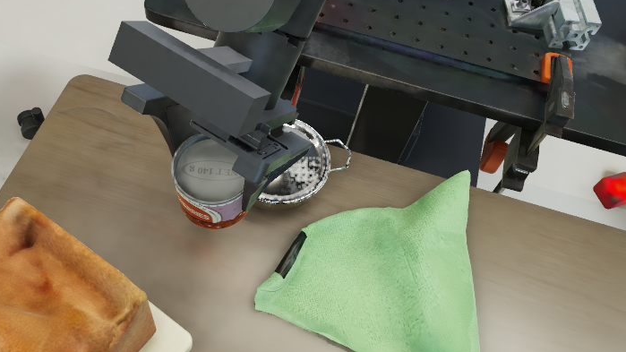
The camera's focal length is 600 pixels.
Query: camera to the surface at column 27, row 38 distance pls
Round it.
Result: Depth: 154 centimetres.
Query: How much distance separates the camera from the surface at column 475, row 209? Round it.
Result: I'd say 61 centimetres.
Query: The steel pot at pixel column 268, row 207 — depth? Round it.
Result: Close to 57 centimetres.
Query: Does the camera see the surface at column 18, row 2 from a shorter distance than the surface at column 449, row 83?
Result: nope
Query: The green towel at pixel column 411, row 284 is how far from the camera? Round it.
Result: Looks like 54 centimetres.
Query: Quick one: depth of the surface at column 388, row 236? Round it.
Result: Depth: 56 centimetres.
Query: Tell me how far into the scene the surface at column 433, row 270 sits, measured from the camera. Round it.
Result: Depth: 53 centimetres.
Query: How far does the surface at column 577, row 334 lie from the point of view of this shot? Round it.
Result: About 56 centimetres.
